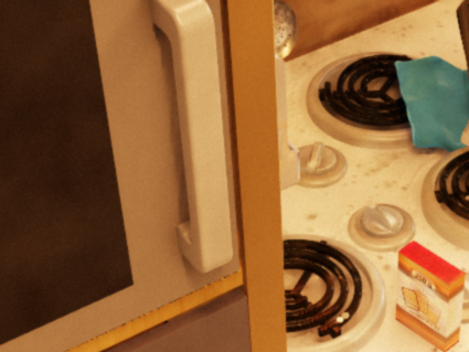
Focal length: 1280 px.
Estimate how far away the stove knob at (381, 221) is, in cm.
101.8
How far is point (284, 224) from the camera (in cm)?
104.0
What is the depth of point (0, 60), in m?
0.568
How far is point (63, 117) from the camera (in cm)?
60.6
